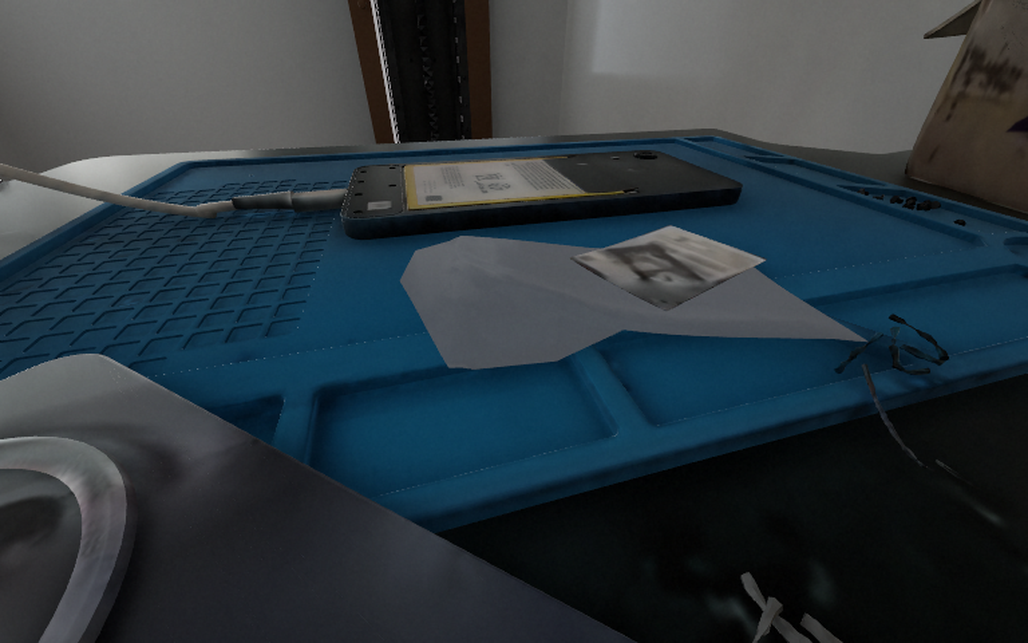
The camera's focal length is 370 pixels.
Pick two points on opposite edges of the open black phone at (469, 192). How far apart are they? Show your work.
Physical size ≈ 19.0 cm
Edges: (293, 209), (710, 170)
Apparent size = √((710 − 293)² + (209 − 170)²) = 419 px
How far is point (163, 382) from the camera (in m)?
0.07
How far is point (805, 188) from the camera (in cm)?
18.4
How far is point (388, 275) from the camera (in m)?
0.11
